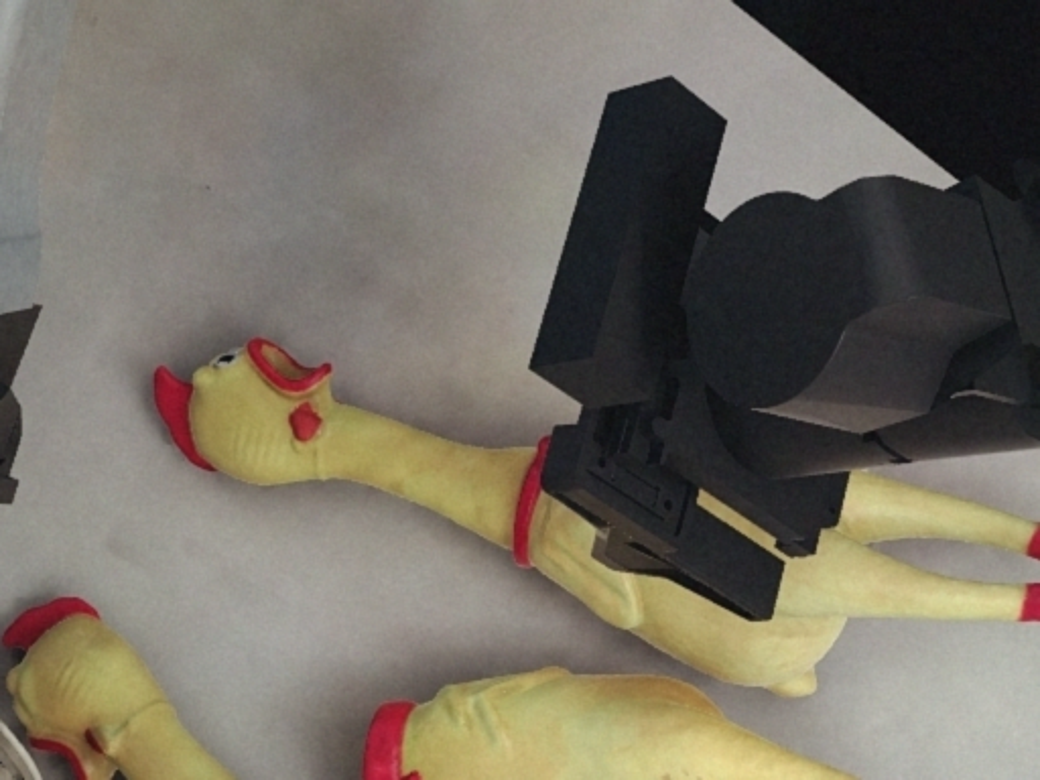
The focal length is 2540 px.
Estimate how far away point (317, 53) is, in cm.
106.0
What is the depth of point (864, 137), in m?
1.042
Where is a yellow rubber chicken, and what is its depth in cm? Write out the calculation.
Location: (98, 689)
Edge pixels: (57, 753), (154, 676)
Size in pixels = √((154 - 57)² + (753 - 676)²) = 124 px
Real size ≈ 4.4 cm
Distance from the camera = focal length × real size / size in pixels = 2540 × 4.4 / 124 = 90.1 cm
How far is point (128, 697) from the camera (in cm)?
91.4
